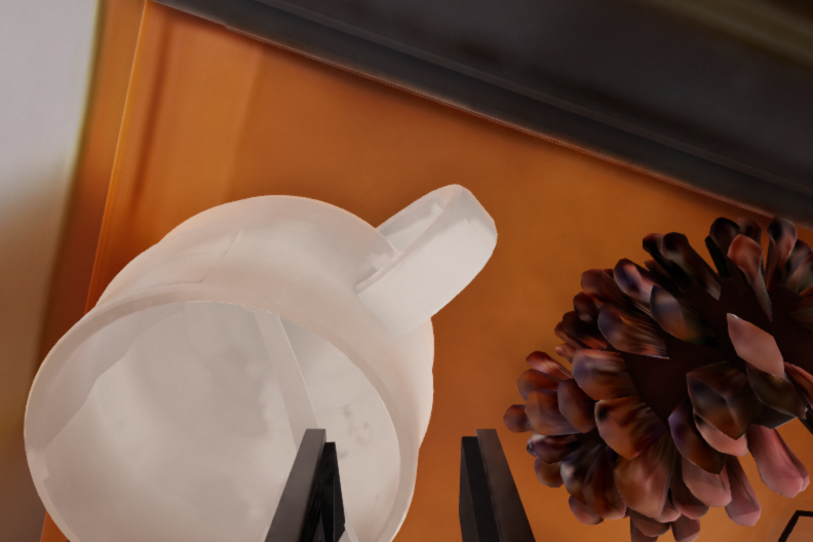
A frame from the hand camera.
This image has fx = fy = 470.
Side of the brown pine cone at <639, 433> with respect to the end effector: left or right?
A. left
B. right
B

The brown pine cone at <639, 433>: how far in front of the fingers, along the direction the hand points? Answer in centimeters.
1.7cm

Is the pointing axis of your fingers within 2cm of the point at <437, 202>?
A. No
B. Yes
A

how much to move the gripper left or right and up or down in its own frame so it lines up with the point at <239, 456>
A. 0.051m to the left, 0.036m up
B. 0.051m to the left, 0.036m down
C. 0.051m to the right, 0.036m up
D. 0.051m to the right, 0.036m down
B

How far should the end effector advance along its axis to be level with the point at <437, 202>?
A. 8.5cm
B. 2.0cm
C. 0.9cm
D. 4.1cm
D

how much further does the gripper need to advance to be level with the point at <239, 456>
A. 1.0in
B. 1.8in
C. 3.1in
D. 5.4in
B

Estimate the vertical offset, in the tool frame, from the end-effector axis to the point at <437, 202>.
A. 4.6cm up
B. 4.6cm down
A

